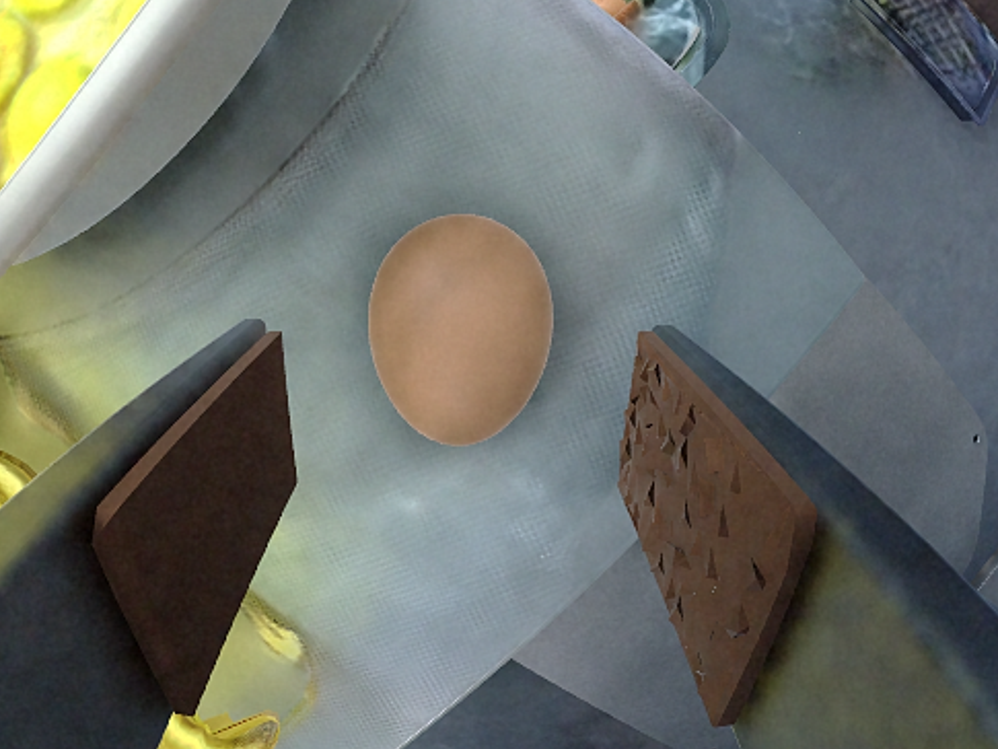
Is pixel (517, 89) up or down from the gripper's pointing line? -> In the gripper's own frame, the vertical direction toward pixel (517, 89) is up.
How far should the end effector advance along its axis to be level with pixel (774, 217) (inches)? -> Projected onto the approach axis, the distance from the fingertips to pixel (774, 217) comes to 3.0 in.
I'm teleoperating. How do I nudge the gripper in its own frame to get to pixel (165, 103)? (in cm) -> In the end effector's frame, the offset from the fingertips to pixel (165, 103) is 6.0 cm left, 5.2 cm up and 3.9 cm forward.
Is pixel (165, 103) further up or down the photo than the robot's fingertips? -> Pixel (165, 103) is further up in the photo.
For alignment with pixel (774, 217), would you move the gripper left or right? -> Relative to my fingers, pixel (774, 217) is on my right.
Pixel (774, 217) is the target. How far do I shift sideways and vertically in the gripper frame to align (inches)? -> To line the gripper up with pixel (774, 217) in its own frame, it should move 3.4 in right and 1.0 in up.
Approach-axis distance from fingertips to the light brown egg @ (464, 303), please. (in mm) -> The forward offset of the light brown egg @ (464, 303) from the gripper's fingertips along the gripper's pointing direction is 34 mm.
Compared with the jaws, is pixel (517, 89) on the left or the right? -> To reach pixel (517, 89), the hand has to go right.
